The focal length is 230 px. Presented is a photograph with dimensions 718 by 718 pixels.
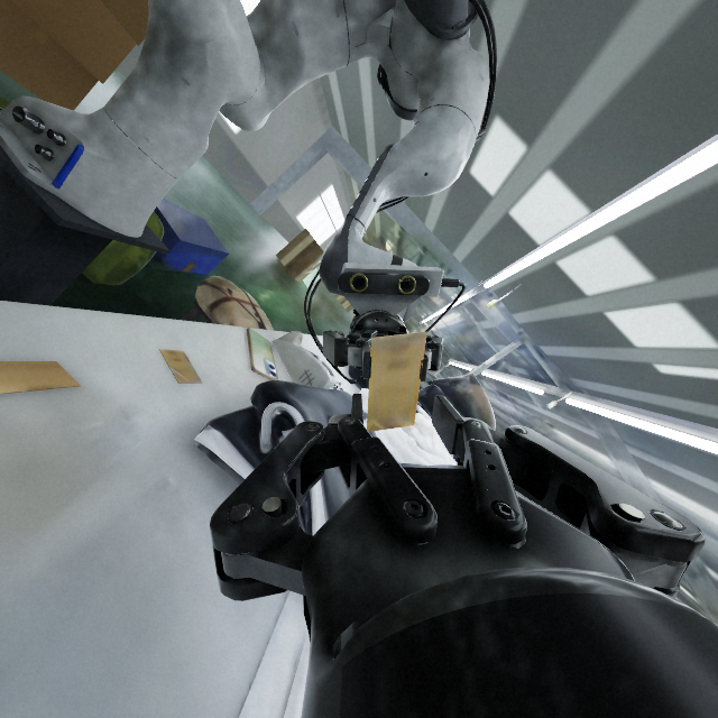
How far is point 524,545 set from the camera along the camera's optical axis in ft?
0.203

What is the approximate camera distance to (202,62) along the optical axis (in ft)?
1.040

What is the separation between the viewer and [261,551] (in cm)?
6.4

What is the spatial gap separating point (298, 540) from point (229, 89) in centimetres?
57.7

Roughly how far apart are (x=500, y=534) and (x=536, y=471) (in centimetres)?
6.7

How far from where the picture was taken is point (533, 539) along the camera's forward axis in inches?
2.52

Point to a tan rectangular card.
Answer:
(397, 368)

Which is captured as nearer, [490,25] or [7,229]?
[490,25]

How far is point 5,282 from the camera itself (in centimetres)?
42.0

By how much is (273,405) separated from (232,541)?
29.6cm

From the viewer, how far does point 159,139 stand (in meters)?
0.372

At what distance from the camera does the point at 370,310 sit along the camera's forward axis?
13.28 inches

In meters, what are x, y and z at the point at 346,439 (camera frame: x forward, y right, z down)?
(0.104, -0.006, 0.036)

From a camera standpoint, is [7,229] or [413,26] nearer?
[413,26]

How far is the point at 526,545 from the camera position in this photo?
0.203ft

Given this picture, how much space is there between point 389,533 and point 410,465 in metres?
0.032

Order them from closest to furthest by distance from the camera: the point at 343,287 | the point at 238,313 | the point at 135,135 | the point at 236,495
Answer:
the point at 236,495
the point at 343,287
the point at 135,135
the point at 238,313

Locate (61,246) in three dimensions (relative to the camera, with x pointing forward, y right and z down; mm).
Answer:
(433, -551, -208)
